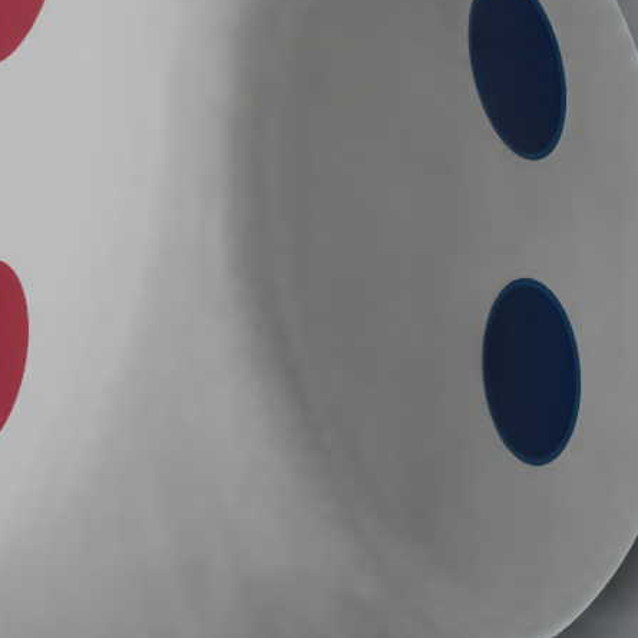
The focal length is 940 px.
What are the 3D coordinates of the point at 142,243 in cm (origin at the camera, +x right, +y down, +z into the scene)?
(-1.1, -0.5, 6.2)

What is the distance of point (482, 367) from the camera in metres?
0.08

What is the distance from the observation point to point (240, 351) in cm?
6.2

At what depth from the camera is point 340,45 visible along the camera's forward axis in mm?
72

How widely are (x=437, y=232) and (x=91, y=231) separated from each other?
1.15 inches

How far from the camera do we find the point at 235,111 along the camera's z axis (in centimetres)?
6.3

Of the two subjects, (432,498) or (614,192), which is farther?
(614,192)

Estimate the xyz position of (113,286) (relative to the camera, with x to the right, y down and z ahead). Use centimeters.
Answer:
(-1.4, -0.2, 6.2)

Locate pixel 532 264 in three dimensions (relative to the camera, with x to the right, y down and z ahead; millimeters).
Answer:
(20, -5, 89)

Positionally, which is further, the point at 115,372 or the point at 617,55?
the point at 617,55

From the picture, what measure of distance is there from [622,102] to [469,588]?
6.0cm

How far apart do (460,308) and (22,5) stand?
1.73 inches

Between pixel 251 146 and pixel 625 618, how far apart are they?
84 mm

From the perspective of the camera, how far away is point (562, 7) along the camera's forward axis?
9.9 cm

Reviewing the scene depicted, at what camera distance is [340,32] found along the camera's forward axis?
72 millimetres

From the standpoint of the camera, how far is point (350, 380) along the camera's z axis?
69 millimetres

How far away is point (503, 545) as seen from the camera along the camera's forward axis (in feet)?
0.27

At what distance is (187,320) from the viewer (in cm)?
6.2
